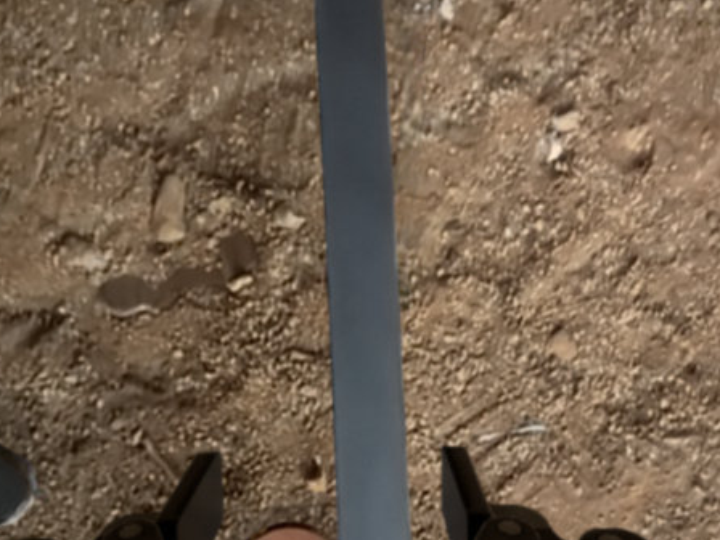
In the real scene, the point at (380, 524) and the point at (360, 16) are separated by 22.7 cm, point to point.
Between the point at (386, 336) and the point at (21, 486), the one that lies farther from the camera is the point at (21, 486).
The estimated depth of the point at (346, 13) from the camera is 24.0 cm.
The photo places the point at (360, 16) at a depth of 24.0 cm.
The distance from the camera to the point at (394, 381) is 22.9 cm.
